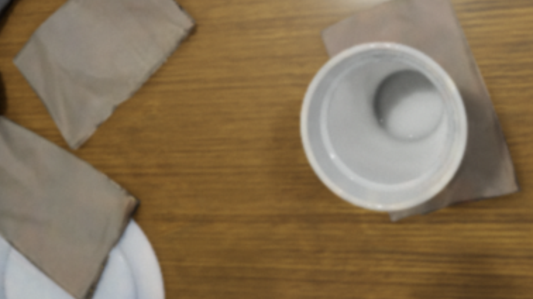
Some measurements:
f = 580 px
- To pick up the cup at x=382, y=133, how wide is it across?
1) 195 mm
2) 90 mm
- 2)
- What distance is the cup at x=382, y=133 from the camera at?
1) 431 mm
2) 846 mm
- 1)
